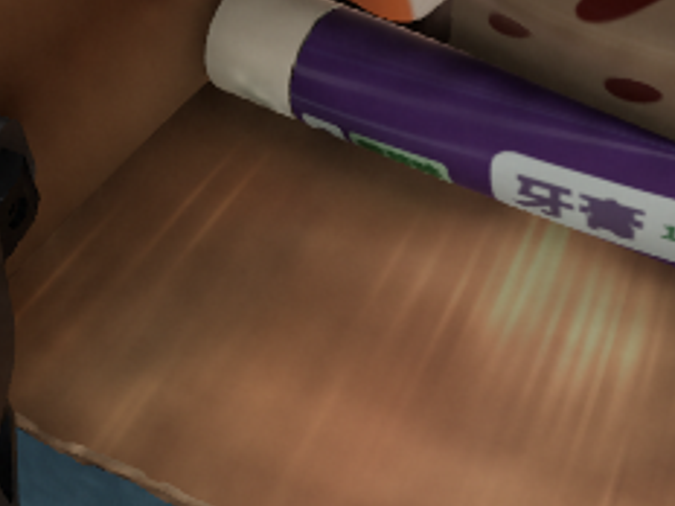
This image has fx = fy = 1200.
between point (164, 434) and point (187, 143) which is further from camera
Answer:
Point (187, 143)
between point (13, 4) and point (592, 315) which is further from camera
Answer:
Point (592, 315)
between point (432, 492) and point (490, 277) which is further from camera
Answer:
Point (490, 277)
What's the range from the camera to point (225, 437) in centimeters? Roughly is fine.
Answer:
Roughly 24 cm
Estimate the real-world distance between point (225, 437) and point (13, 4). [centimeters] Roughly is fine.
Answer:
Roughly 9 cm
